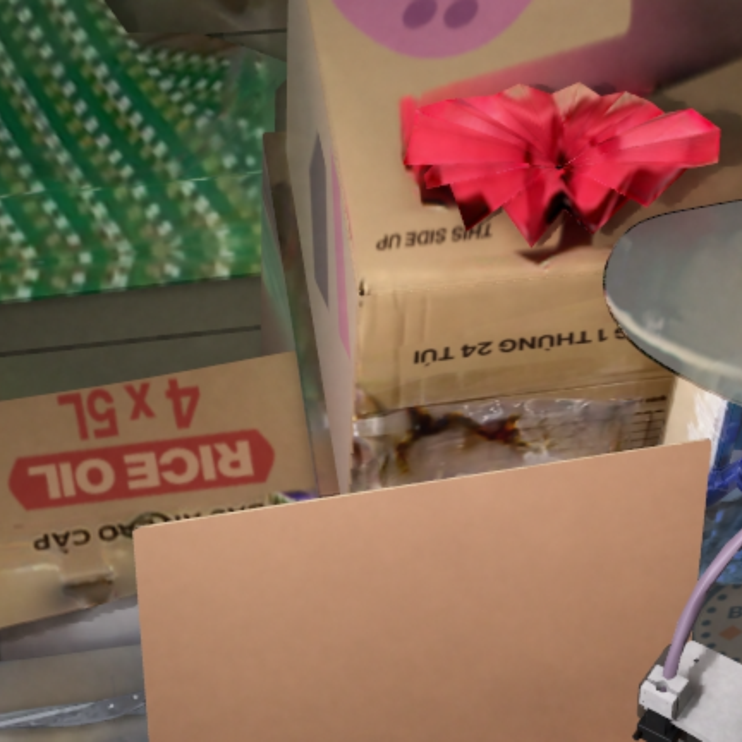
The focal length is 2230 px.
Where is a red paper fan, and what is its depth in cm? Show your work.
Position in the image: (505, 155)
Edge pixels: (426, 185), (717, 127)
Size in the image = sqrt((717 - 426)^2 + (185 - 127)^2) = 297 px
Real size: about 18.8 cm
Distance from the camera = focal length * real size / size in the image = 2230 * 18.8 / 297 = 141.2 cm
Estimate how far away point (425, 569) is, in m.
1.226
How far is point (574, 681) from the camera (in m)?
1.308
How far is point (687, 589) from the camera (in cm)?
129.5
